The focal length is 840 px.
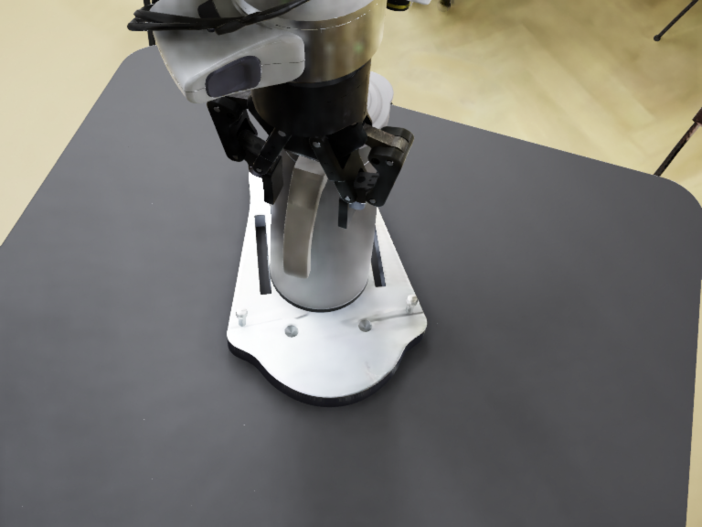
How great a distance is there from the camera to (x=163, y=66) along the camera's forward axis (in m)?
0.992

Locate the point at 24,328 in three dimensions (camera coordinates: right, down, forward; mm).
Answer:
(-307, 60, 788)

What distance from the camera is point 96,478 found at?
714mm

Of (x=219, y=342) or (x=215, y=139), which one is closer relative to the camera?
(x=219, y=342)

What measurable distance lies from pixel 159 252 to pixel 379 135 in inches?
14.76

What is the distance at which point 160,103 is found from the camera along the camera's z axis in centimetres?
95.9

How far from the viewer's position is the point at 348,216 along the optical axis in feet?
2.032

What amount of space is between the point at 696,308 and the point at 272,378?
0.439 meters

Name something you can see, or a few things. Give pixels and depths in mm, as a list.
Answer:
- metal mounting plate (363, 346): 782 mm

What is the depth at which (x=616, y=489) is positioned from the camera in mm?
744

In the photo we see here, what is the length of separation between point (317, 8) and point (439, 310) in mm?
459

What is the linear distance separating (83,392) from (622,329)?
0.521 meters

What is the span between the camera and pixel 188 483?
0.718 m

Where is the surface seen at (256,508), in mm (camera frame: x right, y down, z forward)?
(-80, 207, 710)

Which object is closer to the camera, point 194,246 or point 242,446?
point 242,446

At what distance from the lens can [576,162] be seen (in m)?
0.957

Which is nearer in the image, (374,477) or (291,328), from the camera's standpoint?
(374,477)

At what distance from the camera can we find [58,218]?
2.822 ft
